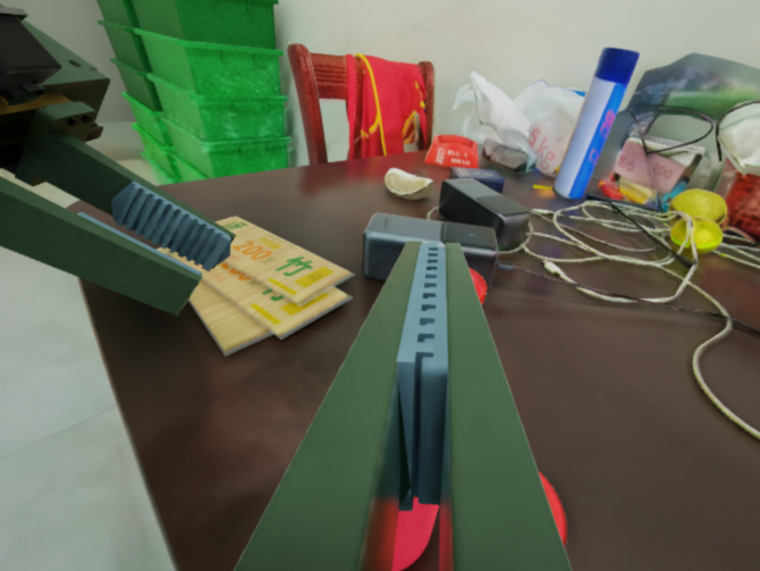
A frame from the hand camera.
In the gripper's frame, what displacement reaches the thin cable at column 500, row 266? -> right by 60 mm / down by 81 mm / forward by 237 mm
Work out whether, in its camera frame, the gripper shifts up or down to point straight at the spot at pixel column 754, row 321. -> down
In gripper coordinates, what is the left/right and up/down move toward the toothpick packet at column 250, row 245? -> left by 183 mm / down by 63 mm
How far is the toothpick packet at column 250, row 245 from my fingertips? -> 305 mm
